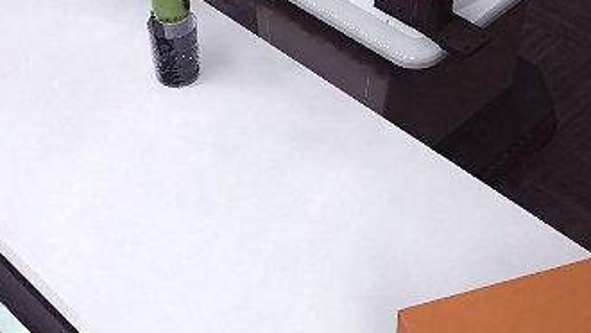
> which is deeper point [541, 99] or point [228, 101]
Point [541, 99]
> What's the depth to the dark grey glass cup near [176, 59] (metres)?
1.60 metres
> Say the depth of point [264, 31]. Answer in metres.
2.20 metres
> Measure the straight-line distance from the dark grey glass cup near [176, 59] to point [264, 31]. Answer in metres.
0.62 metres
> How far back from the lens is point [248, 128] (metres)?
1.58 metres
> Based on this photo, what's the distance between point [228, 101] and point [248, 128] (metres)?
0.07 metres
